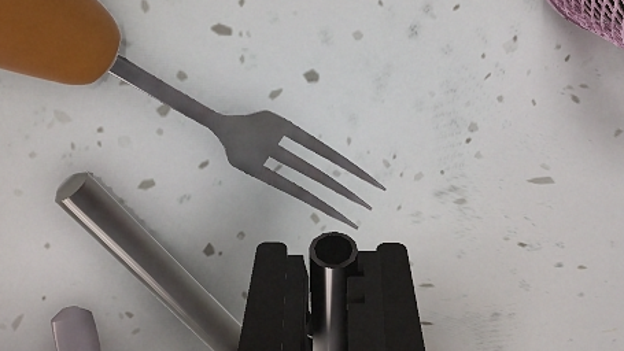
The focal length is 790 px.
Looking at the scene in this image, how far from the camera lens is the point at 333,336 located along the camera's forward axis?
100 mm

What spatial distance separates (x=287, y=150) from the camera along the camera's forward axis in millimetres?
207

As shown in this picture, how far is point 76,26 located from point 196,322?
3.34 inches

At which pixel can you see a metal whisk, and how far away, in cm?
(206,317), 20.6 cm

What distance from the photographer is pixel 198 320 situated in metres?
0.206

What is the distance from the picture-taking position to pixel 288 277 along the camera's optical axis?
9.3cm

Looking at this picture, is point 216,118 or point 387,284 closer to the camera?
point 387,284

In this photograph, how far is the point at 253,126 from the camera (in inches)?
7.74

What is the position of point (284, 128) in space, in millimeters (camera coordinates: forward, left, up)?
(203, 7, 12)

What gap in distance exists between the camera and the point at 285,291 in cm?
9.2

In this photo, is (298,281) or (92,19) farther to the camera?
(92,19)

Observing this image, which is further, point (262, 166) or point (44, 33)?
point (262, 166)

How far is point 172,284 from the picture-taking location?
0.655 ft

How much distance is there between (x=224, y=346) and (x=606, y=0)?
0.421 ft

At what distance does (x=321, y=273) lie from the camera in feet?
0.300

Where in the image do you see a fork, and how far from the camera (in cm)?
(0,22), 14.8 cm

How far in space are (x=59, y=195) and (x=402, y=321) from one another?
0.393ft

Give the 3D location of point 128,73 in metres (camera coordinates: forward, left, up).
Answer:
(0.173, 0.040, 0.022)

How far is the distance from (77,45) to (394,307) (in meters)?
0.098
